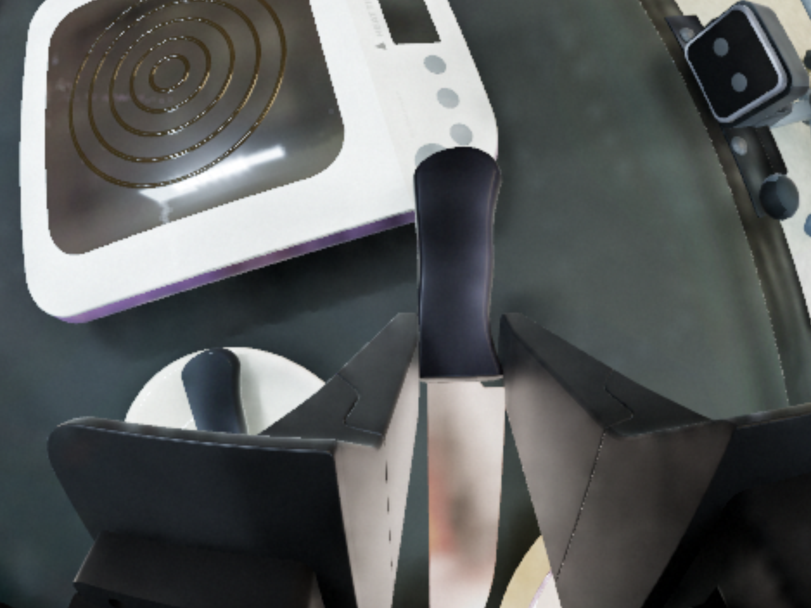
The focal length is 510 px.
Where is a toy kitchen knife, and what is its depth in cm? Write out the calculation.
Pixel: (459, 234)
Opposite edges: (427, 416), (504, 415)
Span in the image = √((504 − 427)² + (416 − 415)²) = 77 px
Physical span ≈ 1.6 cm
Distance = focal length × physical span ÷ span in the image = 510 × 1.6 ÷ 77 = 10.6 cm
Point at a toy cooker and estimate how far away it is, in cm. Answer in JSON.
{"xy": [199, 159], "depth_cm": 15.3}
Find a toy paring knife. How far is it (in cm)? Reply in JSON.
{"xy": [211, 382], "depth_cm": 15.2}
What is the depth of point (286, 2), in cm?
16.8
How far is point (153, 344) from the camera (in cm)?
17.3
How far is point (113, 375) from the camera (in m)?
0.17
